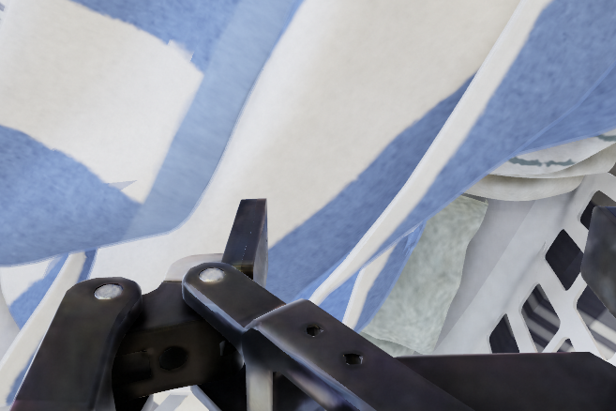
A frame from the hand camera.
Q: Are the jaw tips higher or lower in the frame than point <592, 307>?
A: Higher
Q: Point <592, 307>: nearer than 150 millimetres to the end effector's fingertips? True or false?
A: False
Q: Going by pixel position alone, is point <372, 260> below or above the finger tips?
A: Below
